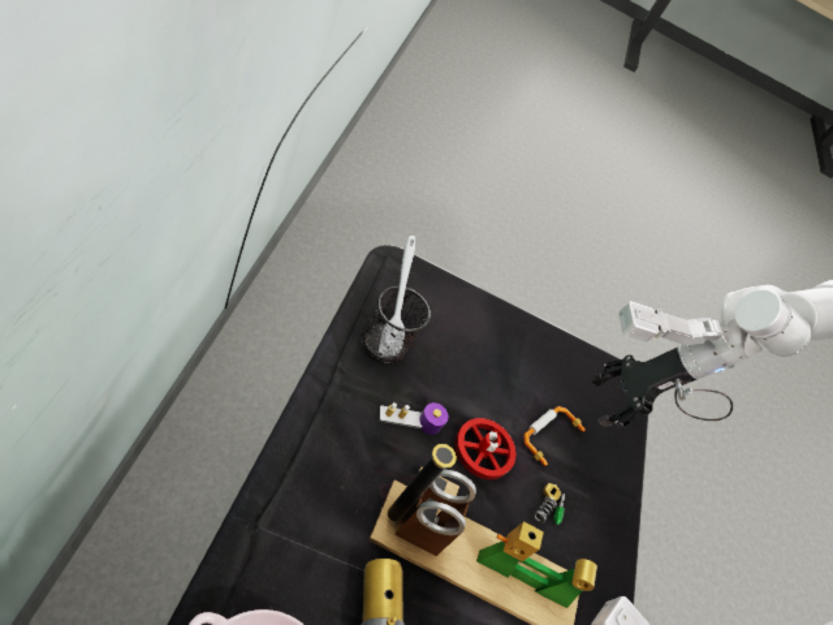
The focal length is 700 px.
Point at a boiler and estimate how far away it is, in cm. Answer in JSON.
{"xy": [387, 578], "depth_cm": 88.4}
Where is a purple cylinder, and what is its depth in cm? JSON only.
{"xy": [434, 414], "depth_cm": 108.4}
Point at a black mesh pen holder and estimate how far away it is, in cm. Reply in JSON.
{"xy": [371, 341], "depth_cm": 115.6}
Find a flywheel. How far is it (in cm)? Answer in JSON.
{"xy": [483, 445], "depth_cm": 109.0}
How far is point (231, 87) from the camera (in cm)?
109.9
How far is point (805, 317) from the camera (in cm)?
92.0
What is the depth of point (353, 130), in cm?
271.7
